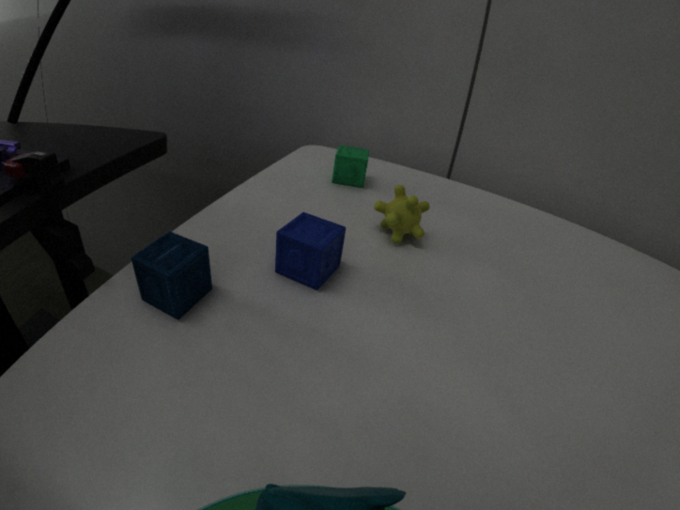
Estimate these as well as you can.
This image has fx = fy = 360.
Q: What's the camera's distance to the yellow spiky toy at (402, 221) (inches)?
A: 17.9 inches
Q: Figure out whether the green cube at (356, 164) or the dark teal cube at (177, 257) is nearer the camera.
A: The dark teal cube
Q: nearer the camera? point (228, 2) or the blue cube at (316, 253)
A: The blue cube at (316, 253)
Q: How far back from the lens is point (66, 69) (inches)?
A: 35.6 inches
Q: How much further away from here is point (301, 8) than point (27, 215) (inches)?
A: 14.2 inches
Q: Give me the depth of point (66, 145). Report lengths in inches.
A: 16.1 inches
